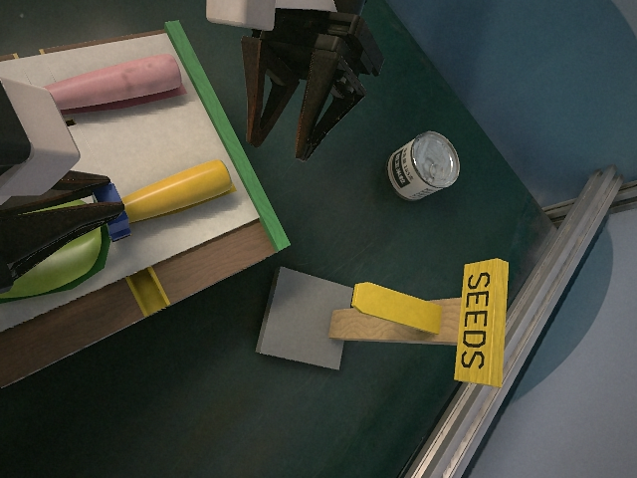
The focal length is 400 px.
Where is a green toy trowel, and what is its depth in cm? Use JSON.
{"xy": [194, 186], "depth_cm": 30.5}
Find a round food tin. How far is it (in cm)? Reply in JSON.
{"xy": [410, 179], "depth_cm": 49.5}
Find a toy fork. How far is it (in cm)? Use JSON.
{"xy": [133, 76], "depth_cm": 30.3}
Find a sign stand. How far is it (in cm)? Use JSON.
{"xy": [321, 313], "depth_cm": 43.1}
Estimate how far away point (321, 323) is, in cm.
42.9
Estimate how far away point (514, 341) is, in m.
0.438
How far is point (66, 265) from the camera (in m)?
0.277
